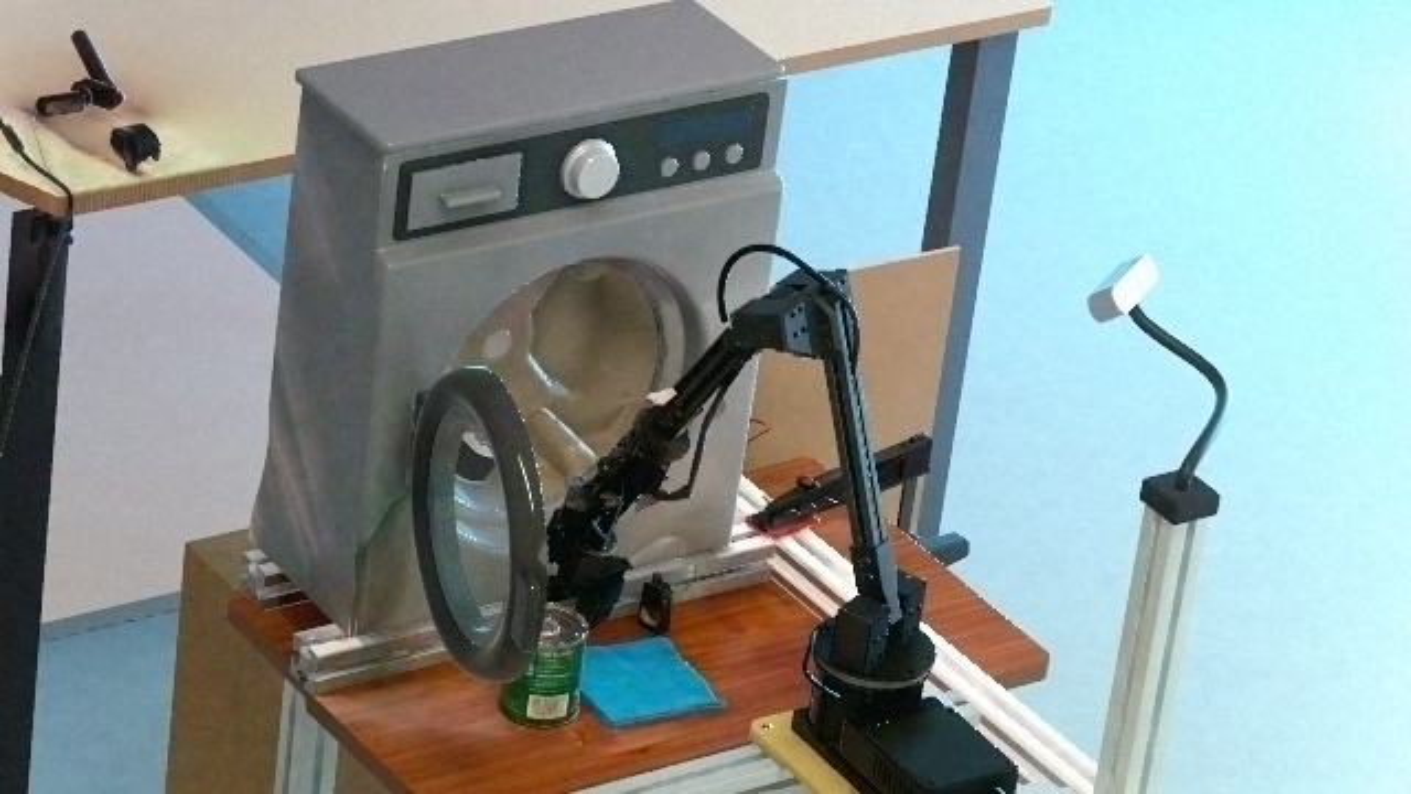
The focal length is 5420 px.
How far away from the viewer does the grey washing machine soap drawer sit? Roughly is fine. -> 4.3 m
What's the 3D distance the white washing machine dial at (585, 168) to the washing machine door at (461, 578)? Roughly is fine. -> 0.3 m
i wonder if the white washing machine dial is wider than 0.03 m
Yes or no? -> Yes
